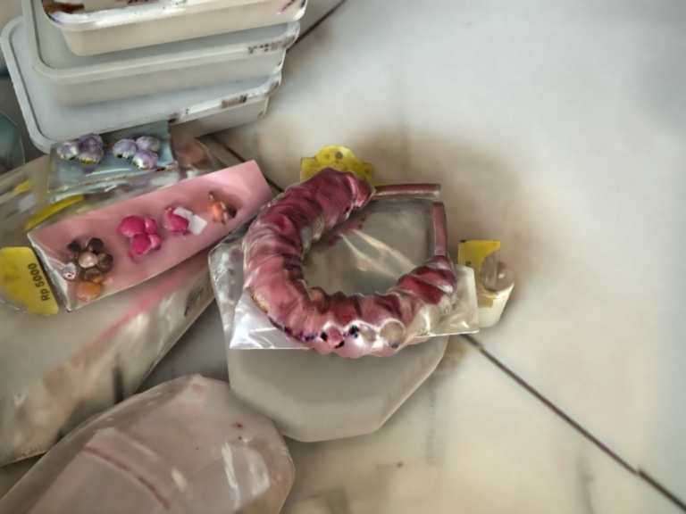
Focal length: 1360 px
Where along the depth axis is the purple hair clip pack near <104, 149>, counting from the camera? Answer: approximately 90.3 centimetres
Find the real distance, not the image one, between the maroon headband pack near <344, 352> and the purple hair clip pack near <104, 149>. Answer: approximately 22.5 centimetres
From where this photo was taken, how far away is the maroon headband pack near <344, 352>? Answer: approximately 80.9 centimetres
What is the depth value of point <270, 512>? Answer: approximately 82.6 centimetres
How far from the camera would you say point <185, 120> is? Answer: approximately 94.3 centimetres
Can you tell if point <298, 276> is more than 39 centimetres away from the camera? Answer: yes
Estimate the distance from the camera to point <179, 416>. Answer: approximately 82.8 centimetres
